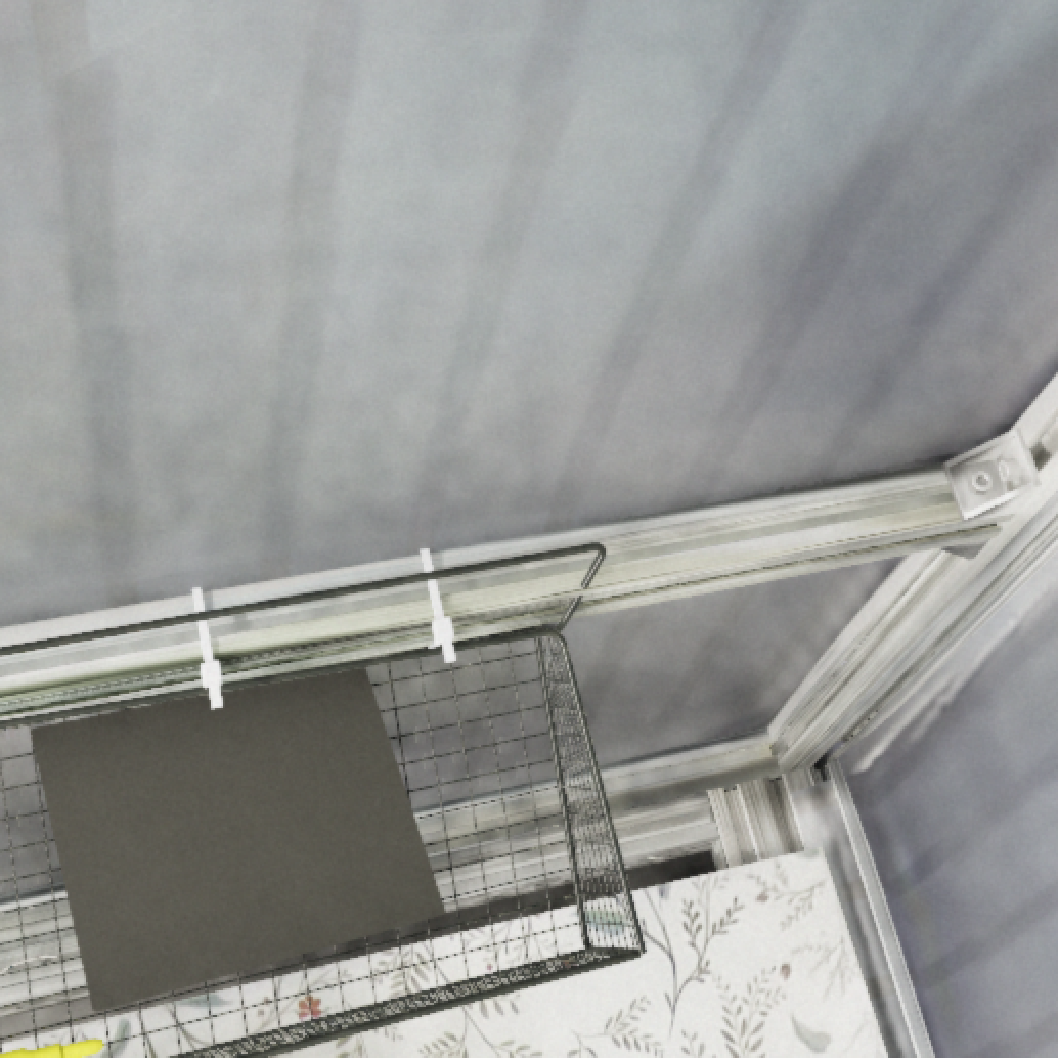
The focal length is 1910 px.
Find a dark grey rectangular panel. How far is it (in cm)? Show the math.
Location: (287, 770)
Endpoints: (61, 871), (400, 776)
Size in the image = sqrt((400 - 61)^2 + (871 - 776)^2) = 352 px
Actual size ≈ 13.9 cm
Depth = focal length * actual size / size in the image = 1910 * 13.9 / 352 = 75.4 cm
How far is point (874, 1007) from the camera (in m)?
1.12
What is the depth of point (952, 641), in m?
1.00
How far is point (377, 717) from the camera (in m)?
0.82
